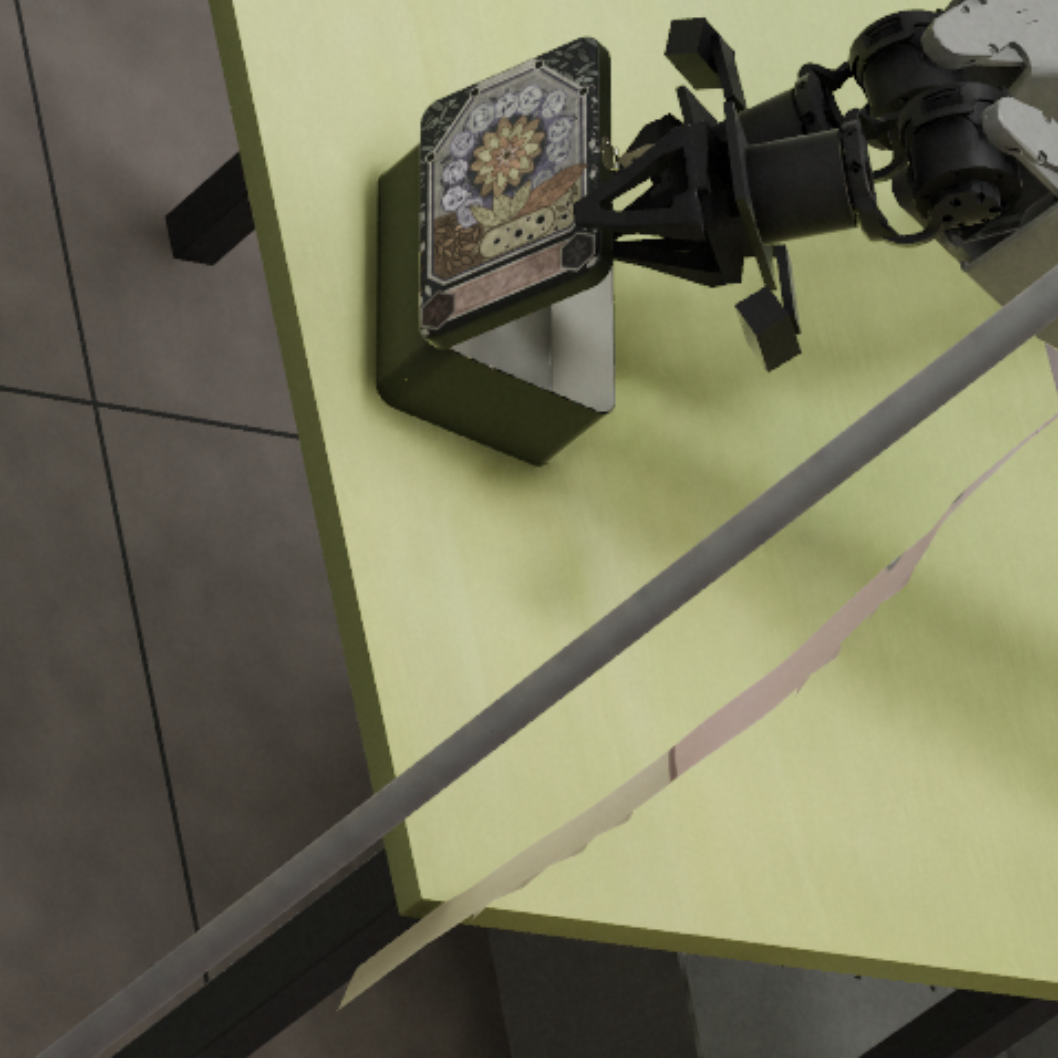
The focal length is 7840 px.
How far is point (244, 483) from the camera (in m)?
5.493
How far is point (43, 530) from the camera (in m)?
5.350
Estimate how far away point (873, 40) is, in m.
4.523
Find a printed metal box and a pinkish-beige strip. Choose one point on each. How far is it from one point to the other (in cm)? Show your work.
Printed metal box: at (494, 339), depth ≈ 460.1 cm
Pinkish-beige strip: at (738, 718), depth ≈ 415.9 cm
Difference across the image ≈ 24.0 cm
Depth difference = 460.1 − 415.9 = 44.2 cm
Distance = √(difference across the image² + depth difference²) = √(24.0² + 44.2²) = 50.3 cm
